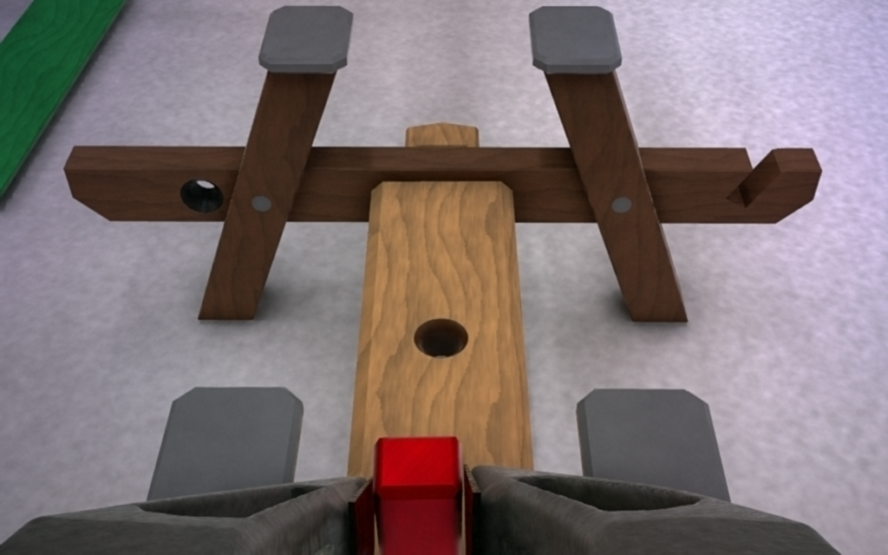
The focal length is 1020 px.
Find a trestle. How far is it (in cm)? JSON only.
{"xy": [649, 179], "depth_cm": 25.9}
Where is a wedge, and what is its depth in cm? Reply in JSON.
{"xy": [401, 466], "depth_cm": 13.7}
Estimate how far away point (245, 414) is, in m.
0.154
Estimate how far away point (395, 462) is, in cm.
13.8
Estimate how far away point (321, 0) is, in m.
0.432
